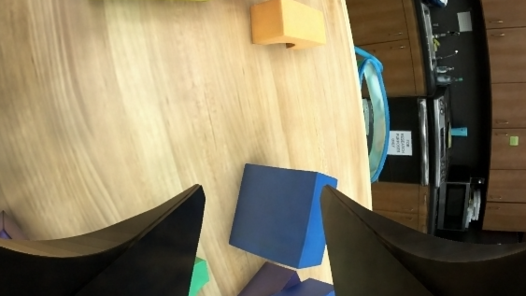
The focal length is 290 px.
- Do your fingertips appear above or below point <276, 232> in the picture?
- Above
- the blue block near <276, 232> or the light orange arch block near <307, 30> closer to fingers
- The blue block
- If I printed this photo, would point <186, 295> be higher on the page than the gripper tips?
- No
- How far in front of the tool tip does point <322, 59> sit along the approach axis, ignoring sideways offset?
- 26.1 cm
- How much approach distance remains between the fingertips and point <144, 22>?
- 11.3 cm
